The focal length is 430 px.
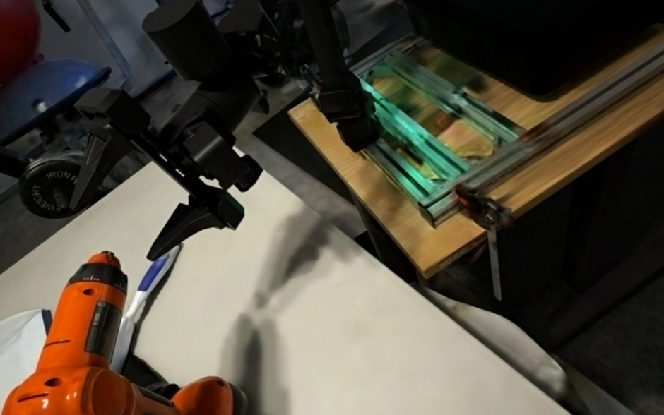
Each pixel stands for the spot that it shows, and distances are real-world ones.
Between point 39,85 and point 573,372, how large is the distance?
218.8 centimetres

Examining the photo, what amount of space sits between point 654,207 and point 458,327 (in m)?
1.29

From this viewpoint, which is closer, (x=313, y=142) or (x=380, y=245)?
(x=313, y=142)

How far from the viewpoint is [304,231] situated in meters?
0.65

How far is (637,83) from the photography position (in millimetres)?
756

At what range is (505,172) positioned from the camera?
739mm

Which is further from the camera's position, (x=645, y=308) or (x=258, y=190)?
(x=645, y=308)

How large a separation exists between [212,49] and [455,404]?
0.42 meters

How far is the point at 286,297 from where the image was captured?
58.2cm

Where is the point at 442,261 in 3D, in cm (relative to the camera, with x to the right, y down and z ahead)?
(18.3, 8.9, 71.0)

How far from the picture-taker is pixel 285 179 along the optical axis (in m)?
2.07

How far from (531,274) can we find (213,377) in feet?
3.91

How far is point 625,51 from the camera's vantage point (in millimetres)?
855

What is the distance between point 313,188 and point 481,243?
1.26m

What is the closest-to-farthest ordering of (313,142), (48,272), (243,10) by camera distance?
(243,10)
(48,272)
(313,142)

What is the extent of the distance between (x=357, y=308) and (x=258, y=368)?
143mm

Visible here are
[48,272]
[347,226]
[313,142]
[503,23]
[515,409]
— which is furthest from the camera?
[347,226]

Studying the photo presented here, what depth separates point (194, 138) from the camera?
1.252 ft

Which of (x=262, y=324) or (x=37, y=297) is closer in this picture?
(x=262, y=324)

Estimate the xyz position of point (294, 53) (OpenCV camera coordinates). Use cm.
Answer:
(-18.5, -76.8, 211.8)

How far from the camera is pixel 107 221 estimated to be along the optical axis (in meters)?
0.83

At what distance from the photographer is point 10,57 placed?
1736 mm

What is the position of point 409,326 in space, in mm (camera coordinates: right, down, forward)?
(90, 139, 502)
